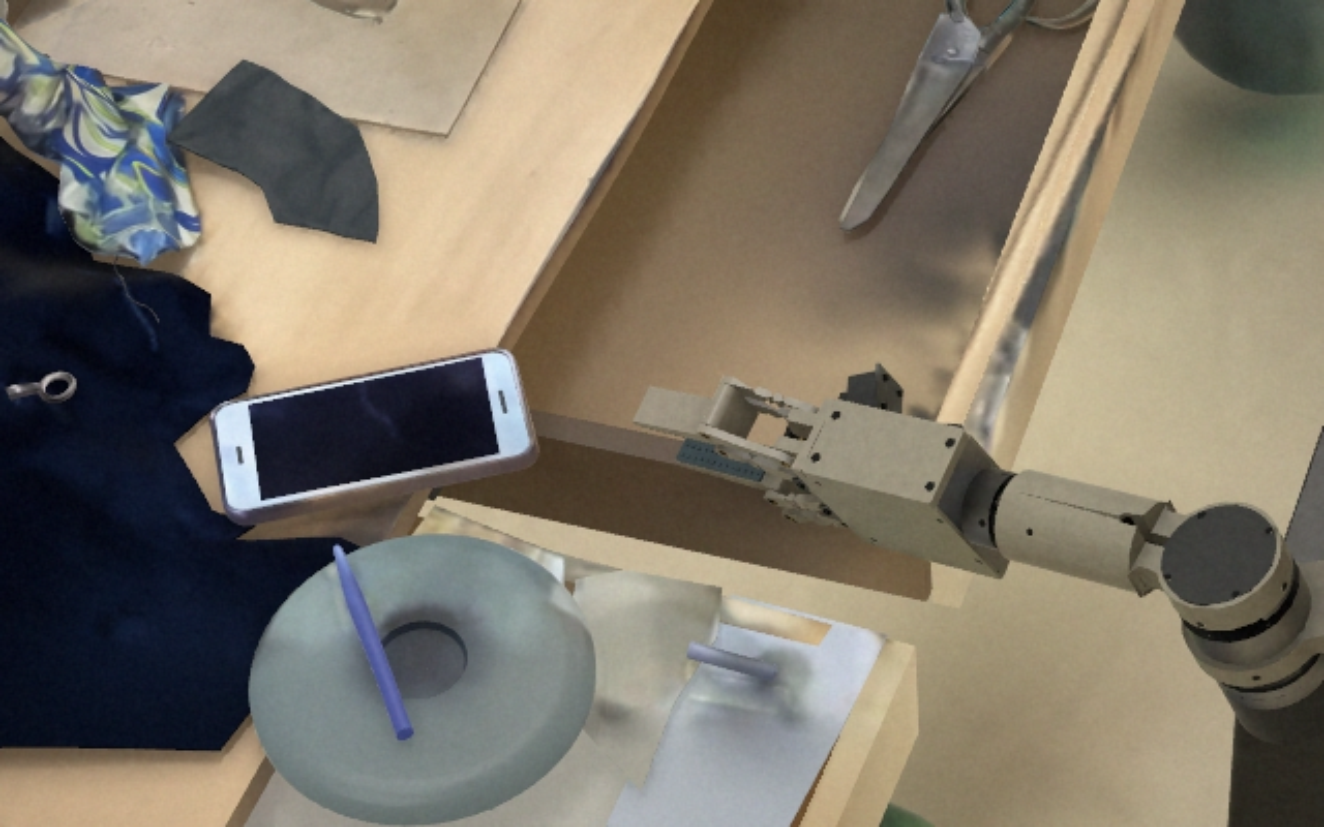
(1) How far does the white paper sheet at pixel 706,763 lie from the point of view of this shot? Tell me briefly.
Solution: Roughly 5.2 ft from the viewpoint.
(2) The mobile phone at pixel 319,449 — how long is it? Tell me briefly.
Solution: Somewhere around 0.5 ft.
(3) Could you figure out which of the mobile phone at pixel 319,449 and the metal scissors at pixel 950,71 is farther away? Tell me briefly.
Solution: Probably the metal scissors.
